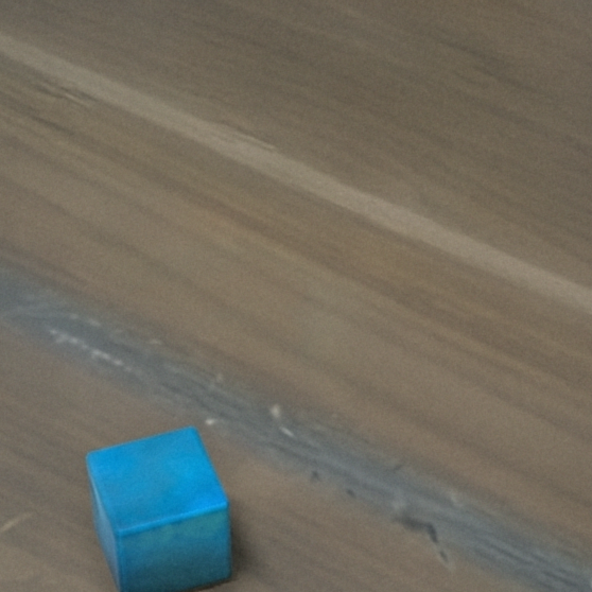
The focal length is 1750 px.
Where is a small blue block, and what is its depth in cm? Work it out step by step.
Location: (163, 511)
Edges: (140, 439), (183, 591)
Span in pixels = sqrt((183 - 140)^2 + (591 - 439)^2) = 158 px
True span: about 3.9 cm
Depth = focal length * true span / span in pixels = 1750 * 3.9 / 158 = 43.2 cm
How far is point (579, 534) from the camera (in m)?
0.449
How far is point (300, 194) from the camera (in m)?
0.553
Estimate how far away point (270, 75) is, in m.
0.603
